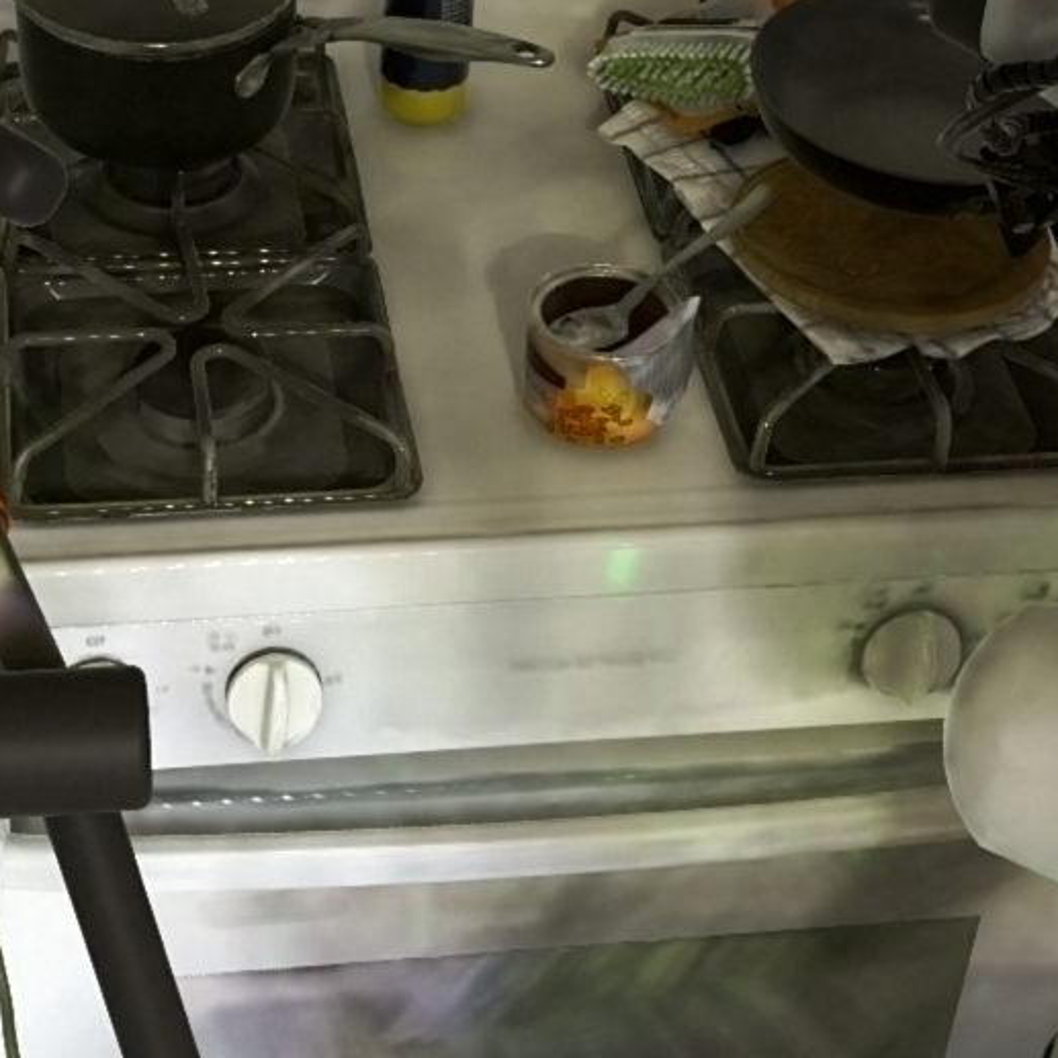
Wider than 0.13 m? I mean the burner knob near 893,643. no
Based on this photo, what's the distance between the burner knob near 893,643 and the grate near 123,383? about 0.43 m
